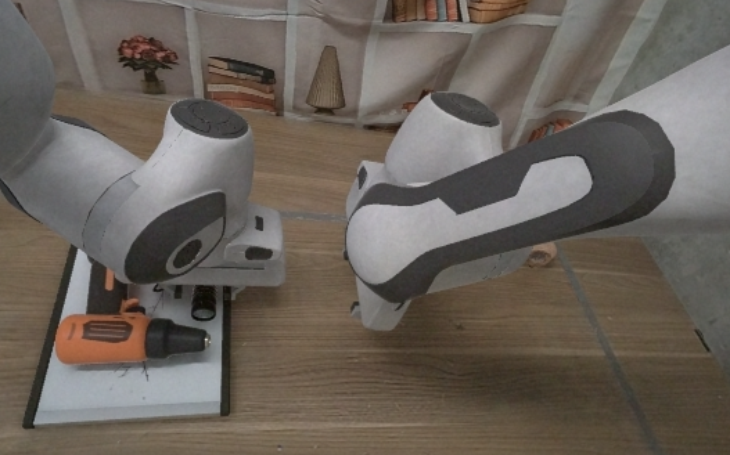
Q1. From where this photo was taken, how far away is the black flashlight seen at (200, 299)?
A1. ~0.633 metres

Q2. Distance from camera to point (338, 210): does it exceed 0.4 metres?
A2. yes

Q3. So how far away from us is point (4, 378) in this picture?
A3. ~0.548 metres

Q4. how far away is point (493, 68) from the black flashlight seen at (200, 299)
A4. ~0.735 metres

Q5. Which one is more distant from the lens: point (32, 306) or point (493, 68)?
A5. point (493, 68)

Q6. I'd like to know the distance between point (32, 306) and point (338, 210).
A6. ~0.469 metres

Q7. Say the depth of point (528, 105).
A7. ~1.067 metres

